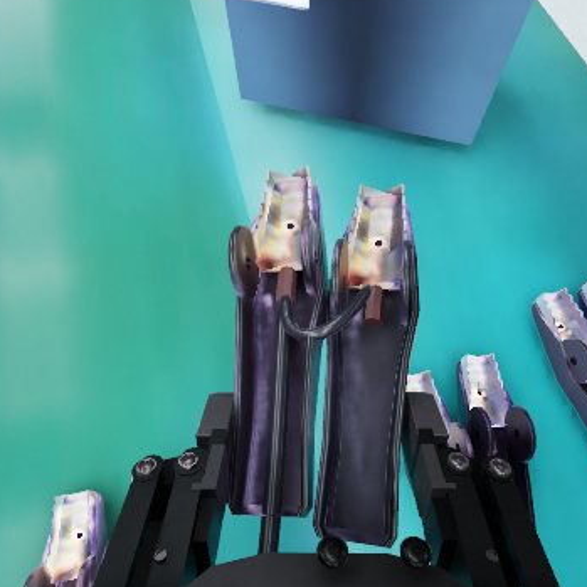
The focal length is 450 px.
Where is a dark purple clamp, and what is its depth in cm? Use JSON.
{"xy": [295, 253], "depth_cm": 16.1}
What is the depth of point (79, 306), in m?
0.28
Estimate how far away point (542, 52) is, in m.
0.38
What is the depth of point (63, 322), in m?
0.28
